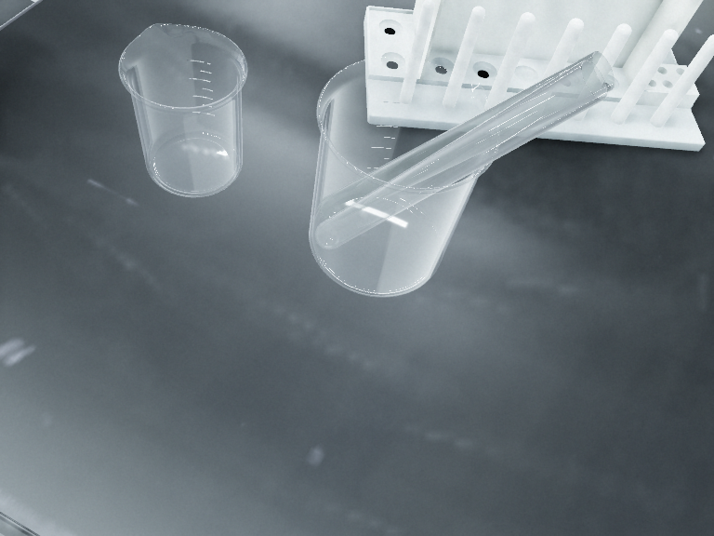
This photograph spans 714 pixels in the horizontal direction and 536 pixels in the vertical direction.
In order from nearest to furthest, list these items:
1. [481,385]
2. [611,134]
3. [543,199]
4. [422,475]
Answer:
[422,475] < [481,385] < [543,199] < [611,134]

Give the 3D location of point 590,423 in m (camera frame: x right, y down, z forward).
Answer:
(0.110, 0.073, 0.299)

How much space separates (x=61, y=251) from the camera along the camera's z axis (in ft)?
1.020

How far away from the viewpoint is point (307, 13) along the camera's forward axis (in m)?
0.435

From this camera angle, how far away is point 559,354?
317mm

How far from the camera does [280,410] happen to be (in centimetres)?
28.3

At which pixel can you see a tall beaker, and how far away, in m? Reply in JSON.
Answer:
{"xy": [370, 108], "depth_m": 0.302}

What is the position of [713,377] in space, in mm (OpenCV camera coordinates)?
(180, 55, 322)

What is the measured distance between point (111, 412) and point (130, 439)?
0.050 ft

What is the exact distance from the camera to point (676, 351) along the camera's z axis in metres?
0.328

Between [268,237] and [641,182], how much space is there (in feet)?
0.755

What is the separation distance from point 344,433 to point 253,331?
0.210 feet

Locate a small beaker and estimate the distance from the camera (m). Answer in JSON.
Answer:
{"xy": [180, 62], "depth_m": 0.322}

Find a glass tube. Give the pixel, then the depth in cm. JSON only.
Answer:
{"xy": [456, 165], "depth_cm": 24.9}

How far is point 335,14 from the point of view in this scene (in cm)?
43.9

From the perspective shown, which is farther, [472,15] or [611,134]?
[611,134]

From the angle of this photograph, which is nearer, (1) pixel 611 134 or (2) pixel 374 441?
(2) pixel 374 441

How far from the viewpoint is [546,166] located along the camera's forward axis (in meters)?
0.387

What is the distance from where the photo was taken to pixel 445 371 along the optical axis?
0.304 metres

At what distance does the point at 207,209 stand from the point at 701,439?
0.268 metres
